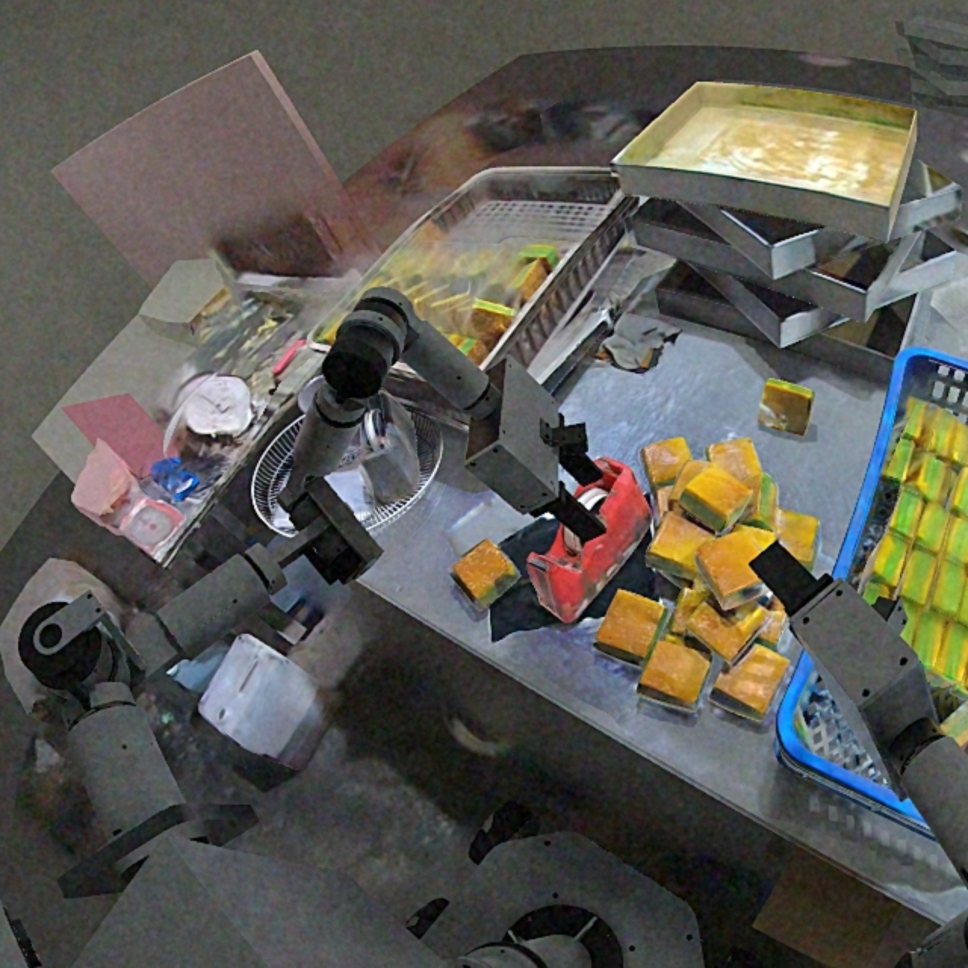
Prompt: Width of the white plastic container please. No need to be exact.
Response: 14 inches

Prompt: Work out how far the blue plastic basket @ [914, 386] is from the camera's viewpoint. No need to be exact.
Response: 27 inches

Prompt: Camera-to-white plastic container range? No need to be exact.
Response: 65 inches

Prompt: Please estimate how far the white plastic container @ [276, 696] lies from the blue plastic basket @ [914, 386]. No need to be exact.
Response: 63 inches

Prompt: Work out how far the rectangular tray @ [834, 148] is from the camera's viewpoint. No need to be exact.
Response: 30 inches

